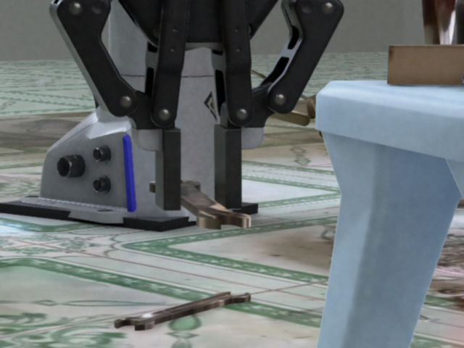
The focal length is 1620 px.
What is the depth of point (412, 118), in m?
0.840
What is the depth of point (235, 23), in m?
0.735
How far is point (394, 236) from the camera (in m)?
0.941
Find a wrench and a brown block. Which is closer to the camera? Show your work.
Wrench: at (217, 215), depth ~ 70.9 cm
Brown block: at (426, 72), depth ~ 93.1 cm
Depths: 70.9 < 93.1
Answer: wrench
